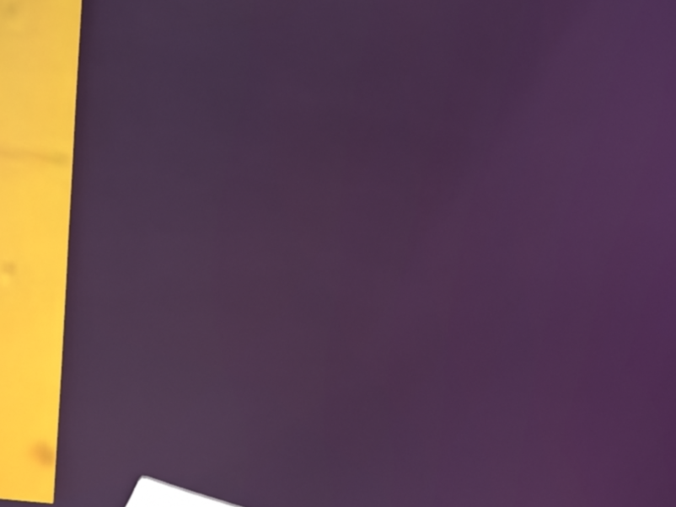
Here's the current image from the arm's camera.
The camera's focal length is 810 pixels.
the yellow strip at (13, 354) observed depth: 0.178m.
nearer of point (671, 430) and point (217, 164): Point (217, 164).
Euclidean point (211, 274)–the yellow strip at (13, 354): 0.047m.
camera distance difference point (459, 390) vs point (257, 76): 0.033m.
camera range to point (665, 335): 0.194m.
